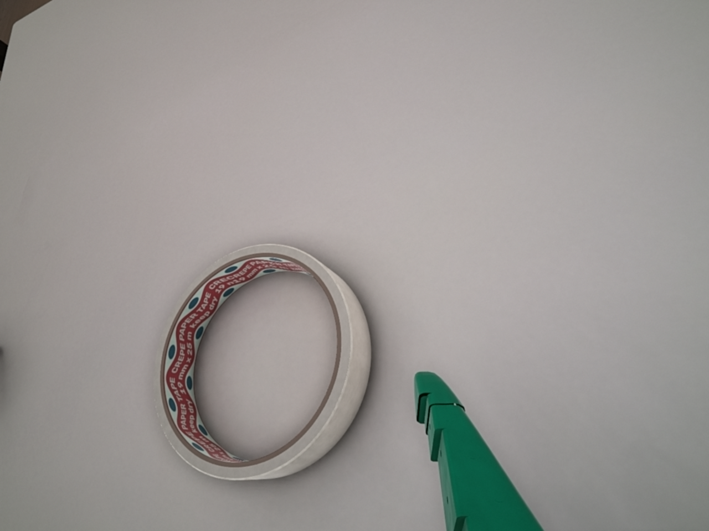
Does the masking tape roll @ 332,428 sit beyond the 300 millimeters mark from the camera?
No.
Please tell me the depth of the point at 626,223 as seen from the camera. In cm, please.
17.2 centimeters.
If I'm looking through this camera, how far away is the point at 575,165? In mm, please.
186 millimeters.
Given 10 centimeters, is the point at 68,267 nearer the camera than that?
No.
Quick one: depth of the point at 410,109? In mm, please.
226 millimeters.
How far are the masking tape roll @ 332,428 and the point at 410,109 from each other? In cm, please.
14.1 centimeters.
